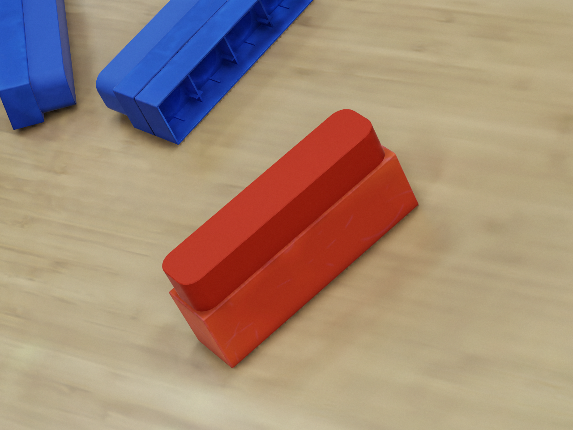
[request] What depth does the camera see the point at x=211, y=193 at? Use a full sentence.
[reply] Measured from the camera, the point at x=211, y=193 is 1007 millimetres away.
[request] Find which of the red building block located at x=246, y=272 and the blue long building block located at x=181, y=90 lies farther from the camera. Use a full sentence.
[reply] Between the red building block located at x=246, y=272 and the blue long building block located at x=181, y=90, the object deeper in the scene is the blue long building block.
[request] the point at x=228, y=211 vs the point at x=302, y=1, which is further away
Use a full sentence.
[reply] Comparing the point at x=228, y=211 with the point at x=302, y=1, the object at greater depth is the point at x=302, y=1.
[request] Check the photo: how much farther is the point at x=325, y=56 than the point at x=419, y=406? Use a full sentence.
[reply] The point at x=325, y=56 is farther from the camera than the point at x=419, y=406 by 193 millimetres.
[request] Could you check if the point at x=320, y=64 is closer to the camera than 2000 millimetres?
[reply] yep
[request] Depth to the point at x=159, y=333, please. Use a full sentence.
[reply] The z-distance from the camera to the point at x=159, y=333 is 950 millimetres.
